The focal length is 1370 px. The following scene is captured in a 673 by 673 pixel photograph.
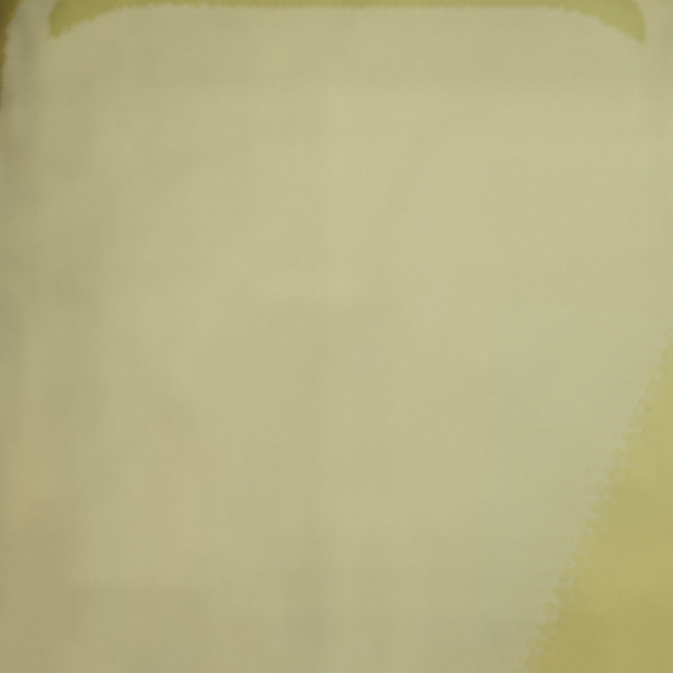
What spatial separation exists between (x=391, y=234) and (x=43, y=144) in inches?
1.41

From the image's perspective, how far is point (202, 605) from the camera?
0.12 metres

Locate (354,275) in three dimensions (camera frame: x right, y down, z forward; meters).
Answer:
(0.002, -0.006, 0.131)

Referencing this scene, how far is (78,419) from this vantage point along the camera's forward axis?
0.413 ft

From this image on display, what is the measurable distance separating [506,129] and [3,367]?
5.4 cm

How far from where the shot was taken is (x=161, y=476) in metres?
0.12

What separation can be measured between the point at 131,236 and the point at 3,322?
0.048ft

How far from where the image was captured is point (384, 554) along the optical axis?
0.398 feet

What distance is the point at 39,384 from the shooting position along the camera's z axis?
127 millimetres

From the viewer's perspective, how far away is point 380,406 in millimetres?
126

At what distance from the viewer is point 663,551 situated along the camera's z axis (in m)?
0.12

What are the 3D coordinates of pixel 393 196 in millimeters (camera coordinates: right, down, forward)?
(6, -14, 134)

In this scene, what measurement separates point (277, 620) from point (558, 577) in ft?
0.08

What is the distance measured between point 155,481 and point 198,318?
0.052 ft

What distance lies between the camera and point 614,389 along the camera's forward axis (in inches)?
4.99

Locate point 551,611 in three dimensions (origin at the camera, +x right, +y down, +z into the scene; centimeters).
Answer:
(1.9, 2.4, 12.0)

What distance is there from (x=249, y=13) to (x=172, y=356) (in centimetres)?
3.9

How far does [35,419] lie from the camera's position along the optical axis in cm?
12.6
